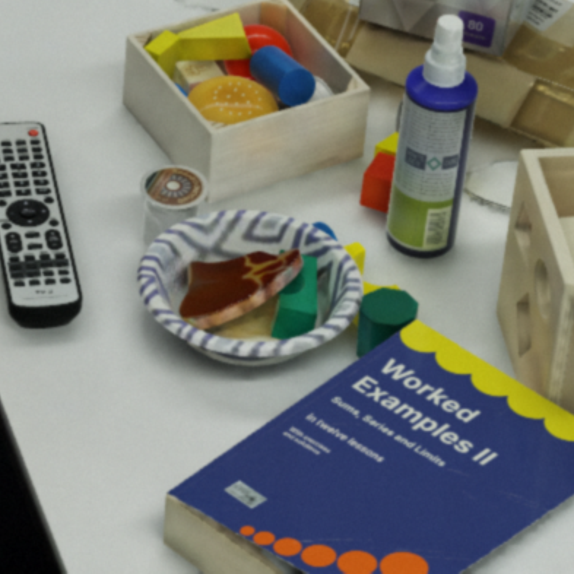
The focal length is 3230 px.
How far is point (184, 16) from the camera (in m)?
2.480
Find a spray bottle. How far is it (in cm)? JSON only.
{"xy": [428, 215], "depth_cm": 224.0}
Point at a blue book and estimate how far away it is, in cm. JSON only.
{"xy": [329, 487], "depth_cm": 199.7}
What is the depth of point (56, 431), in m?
2.088
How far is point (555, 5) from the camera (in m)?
2.450
